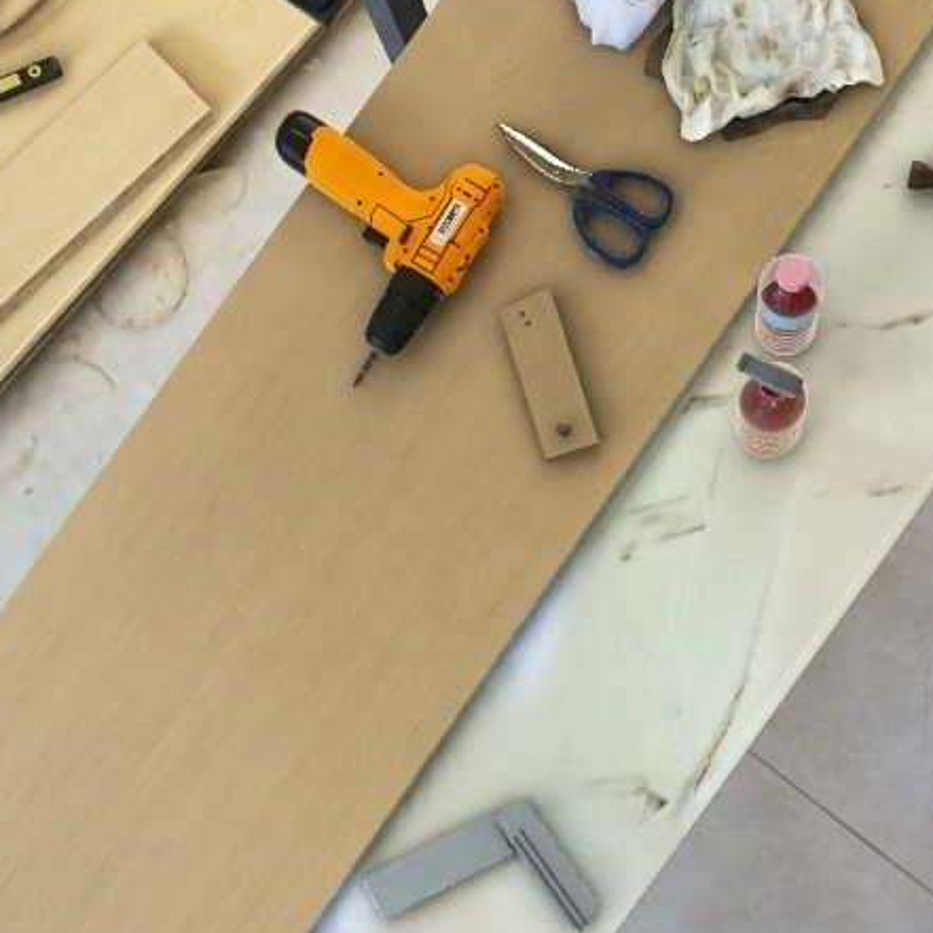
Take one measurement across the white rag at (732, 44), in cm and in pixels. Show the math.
True size ≈ 18.4 cm
Edges: (662, 65), (854, 8)
Size in pixels = √((854 − 662)² + (65 − 8)²) = 200 px
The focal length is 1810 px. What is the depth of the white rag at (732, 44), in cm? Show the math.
Depth = focal length × true size ÷ size in pixels = 1810 × 18.4 ÷ 200 = 166.5 cm
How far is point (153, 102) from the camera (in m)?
2.39
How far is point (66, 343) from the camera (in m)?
2.43
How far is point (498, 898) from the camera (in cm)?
159.0
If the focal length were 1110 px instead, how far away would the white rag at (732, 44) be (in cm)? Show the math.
Depth = focal length × true size ÷ size in pixels = 1110 × 18.4 ÷ 200 = 102.1 cm
